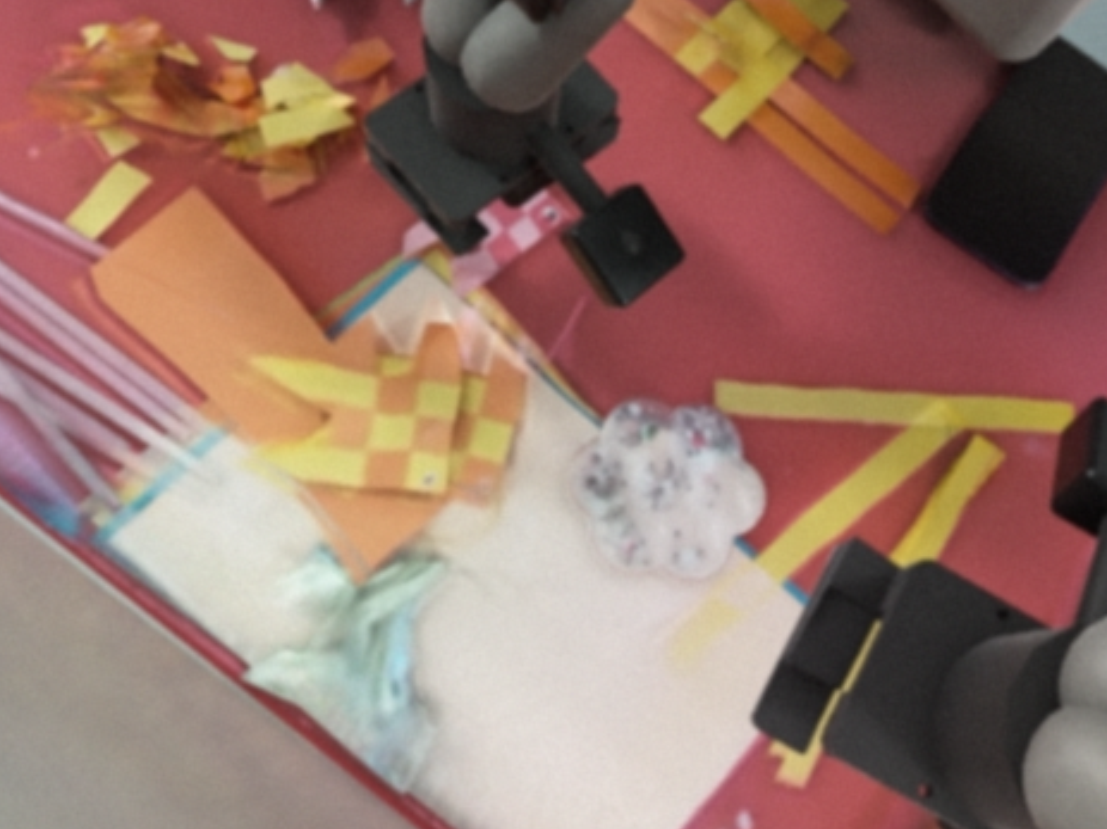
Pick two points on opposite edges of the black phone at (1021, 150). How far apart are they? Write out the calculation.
True span ≈ 8.8 cm
Opposite edges: (975, 120), (1097, 199)
Span in the image = sqrt((1097 - 975)^2 + (199 - 120)^2) = 145 px
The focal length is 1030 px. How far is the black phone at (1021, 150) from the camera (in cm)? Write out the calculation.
Depth = focal length * true span / span in the image = 1030 * 8.8 / 145 = 62.5 cm
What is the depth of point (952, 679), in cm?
29.4
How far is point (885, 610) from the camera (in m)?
0.31
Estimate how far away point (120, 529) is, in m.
0.50
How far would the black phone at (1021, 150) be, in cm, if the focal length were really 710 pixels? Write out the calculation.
Depth = focal length * true span / span in the image = 710 * 8.8 / 145 = 43.1 cm
